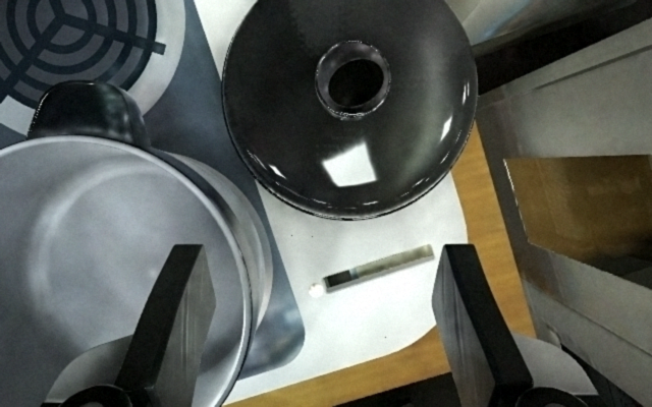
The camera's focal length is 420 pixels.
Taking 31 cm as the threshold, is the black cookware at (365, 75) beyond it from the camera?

no

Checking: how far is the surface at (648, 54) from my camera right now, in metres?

0.448 m

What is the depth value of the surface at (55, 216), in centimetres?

20.6 cm

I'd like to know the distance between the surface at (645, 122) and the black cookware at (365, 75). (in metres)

0.475 m

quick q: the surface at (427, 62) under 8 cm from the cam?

no

